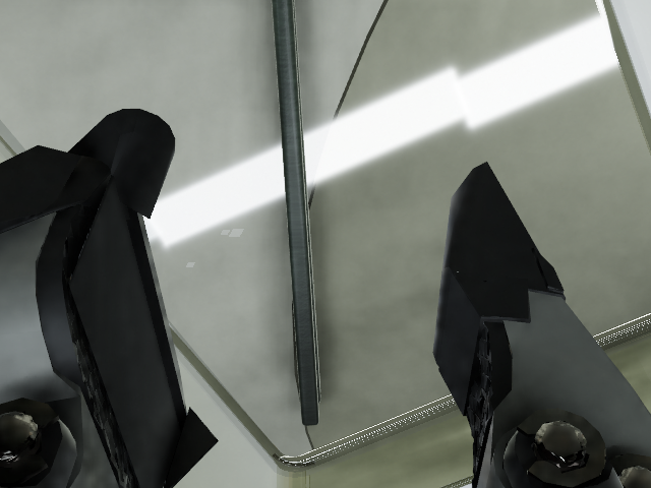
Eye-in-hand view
Relative to the camera, point [99, 290] sits at a depth of 0.093 m.
Of point [554, 436] and point [498, 338], the camera is closer to point [554, 436].
In this image, the depth of point [472, 200] is roughly 0.119 m.
The depth of point [23, 367] is 0.083 m.
The actual distance between point [110, 341] and point [498, 338] is close to 0.046 m.
From the viewpoint of this photo, point [110, 341] is 0.098 m away.
